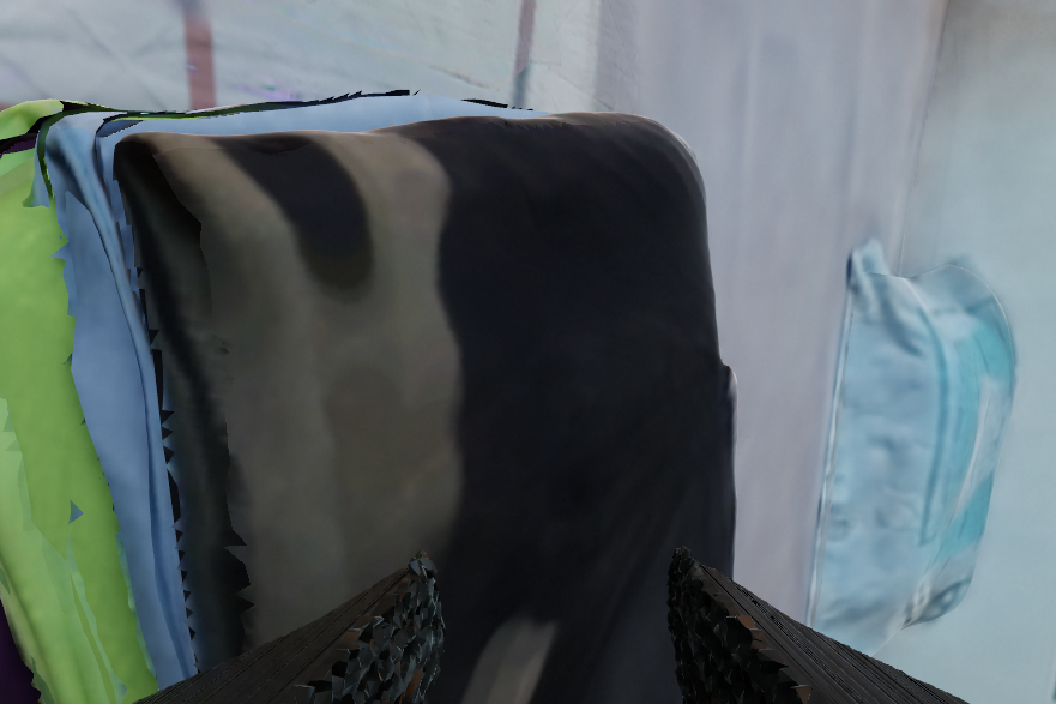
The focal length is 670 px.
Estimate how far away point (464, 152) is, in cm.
16.2
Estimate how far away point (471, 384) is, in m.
0.16
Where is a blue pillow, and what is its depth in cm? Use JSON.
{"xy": [936, 329], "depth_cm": 106.4}
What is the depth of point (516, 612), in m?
0.19
